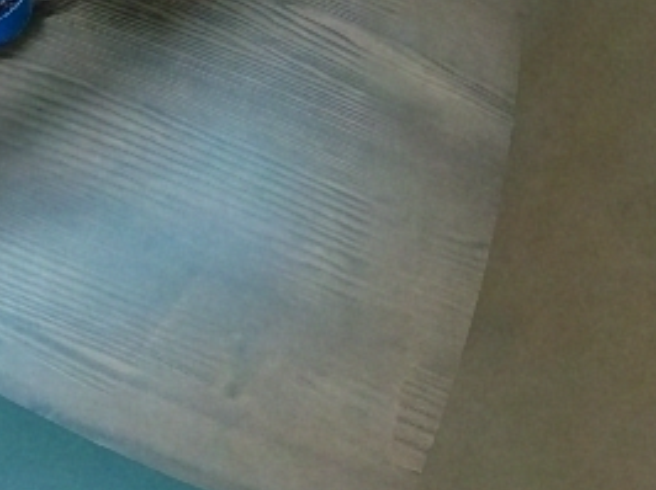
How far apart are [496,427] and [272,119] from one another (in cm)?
31.0

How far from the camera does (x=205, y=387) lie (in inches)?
17.06

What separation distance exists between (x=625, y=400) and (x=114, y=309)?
0.355m

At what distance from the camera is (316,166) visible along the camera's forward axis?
503 millimetres

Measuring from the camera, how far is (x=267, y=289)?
1.525ft

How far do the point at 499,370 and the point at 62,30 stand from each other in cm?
47.0

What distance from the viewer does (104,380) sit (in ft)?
1.354

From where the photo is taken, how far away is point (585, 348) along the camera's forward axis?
0.340 meters

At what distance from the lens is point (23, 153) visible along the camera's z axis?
433 mm

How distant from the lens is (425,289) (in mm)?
503

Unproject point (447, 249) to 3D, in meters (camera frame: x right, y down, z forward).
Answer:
(0.107, 0.006, 0.518)

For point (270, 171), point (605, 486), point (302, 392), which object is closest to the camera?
point (605, 486)

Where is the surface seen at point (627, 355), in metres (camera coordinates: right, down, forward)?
(0.170, 0.063, 0.300)

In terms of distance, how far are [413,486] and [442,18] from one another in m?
0.448

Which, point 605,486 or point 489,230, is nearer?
point 605,486

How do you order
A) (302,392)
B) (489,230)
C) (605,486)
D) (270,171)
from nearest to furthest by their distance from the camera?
(605,486), (302,392), (270,171), (489,230)

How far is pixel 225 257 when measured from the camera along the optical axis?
462 millimetres

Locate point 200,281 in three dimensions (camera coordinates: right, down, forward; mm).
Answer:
(-98, 29, 451)

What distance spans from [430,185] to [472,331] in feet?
0.436

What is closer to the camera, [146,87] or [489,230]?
[146,87]

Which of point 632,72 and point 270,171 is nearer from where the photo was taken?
point 632,72

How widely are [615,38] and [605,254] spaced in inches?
7.03

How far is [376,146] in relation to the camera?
0.523 meters
